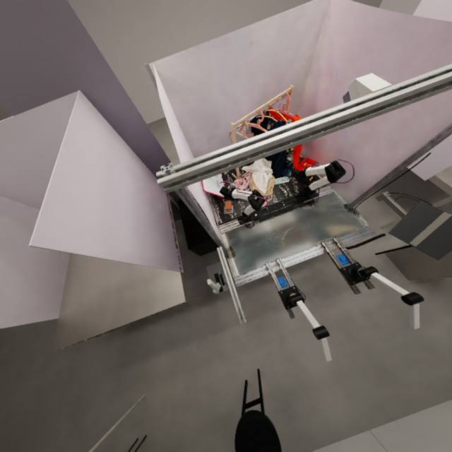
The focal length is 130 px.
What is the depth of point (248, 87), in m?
1.078
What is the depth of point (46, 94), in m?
0.803
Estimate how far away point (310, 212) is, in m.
1.259
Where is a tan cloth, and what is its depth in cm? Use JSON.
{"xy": [270, 187], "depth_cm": 139.1}
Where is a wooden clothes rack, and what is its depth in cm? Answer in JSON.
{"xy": [290, 94], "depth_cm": 109.7}
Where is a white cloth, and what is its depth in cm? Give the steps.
Pixel: (261, 168)
Opposite edges: (253, 180), (271, 165)
Span in the image = √((271 - 253)² + (180 - 165)²) = 23 px
Actual span ≈ 26.1 cm
Distance from the camera = focal length × actual span / span in the image = 130 × 26.1 / 23 = 147.5 cm
